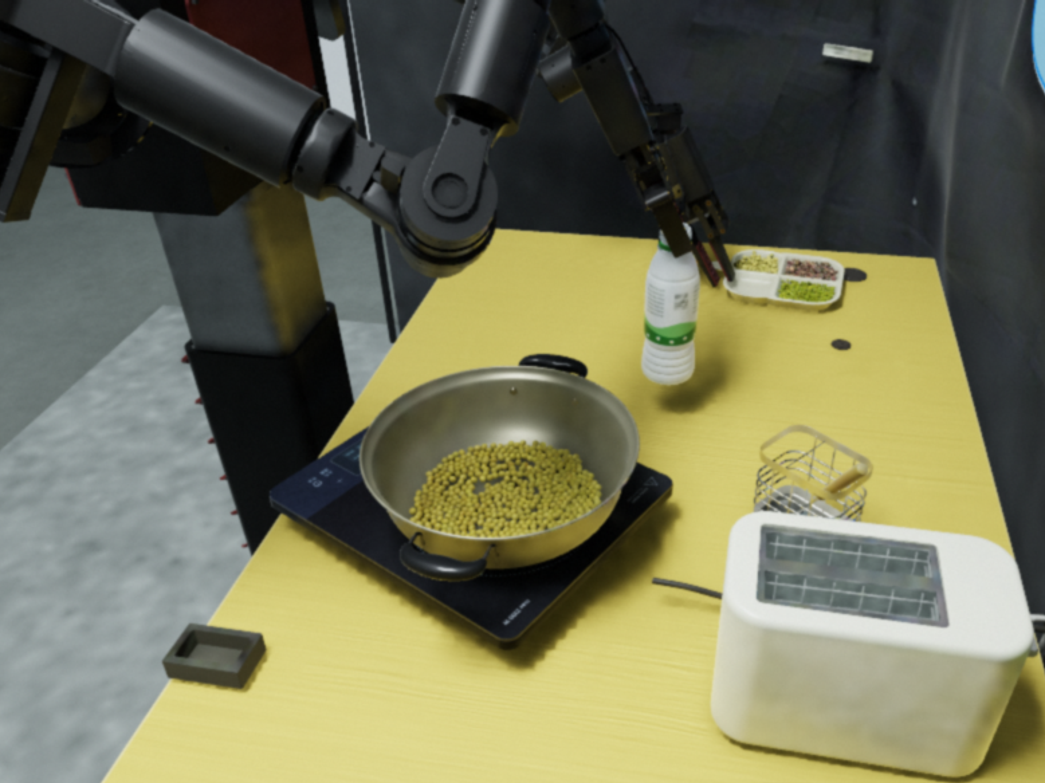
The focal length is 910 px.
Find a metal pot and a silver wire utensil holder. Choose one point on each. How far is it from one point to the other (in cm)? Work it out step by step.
Metal pot: pixel (425, 436), depth ~ 96.9 cm
Silver wire utensil holder: pixel (793, 495), depth ~ 99.8 cm
Offset in the image plane ~ 40.2 cm
Depth offset = 99.8 - 96.9 = 2.9 cm
Distance = sqrt(offset in the image plane**2 + depth offset**2) = sqrt(40.2**2 + 2.9**2) = 40.3 cm
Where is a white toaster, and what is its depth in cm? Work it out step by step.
Location: (801, 613)
Edges: (719, 626), (1024, 663)
Apparent size = sqrt((1024 - 719)**2 + (663 - 626)**2) = 307 px
Real size ~ 21.2 cm
Distance from the camera = focal length * real size / apparent size = 910 * 21.2 / 307 = 62.8 cm
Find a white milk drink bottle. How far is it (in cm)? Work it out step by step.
Location: (676, 364)
Edges: (645, 306), (697, 308)
Apparent size = sqrt((697 - 645)**2 + (308 - 306)**2) = 52 px
Real size ~ 5.9 cm
Distance from the camera = focal length * real size / apparent size = 910 * 5.9 / 52 = 103.2 cm
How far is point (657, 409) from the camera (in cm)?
114.0
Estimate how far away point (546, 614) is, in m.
0.818
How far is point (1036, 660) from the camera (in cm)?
82.2
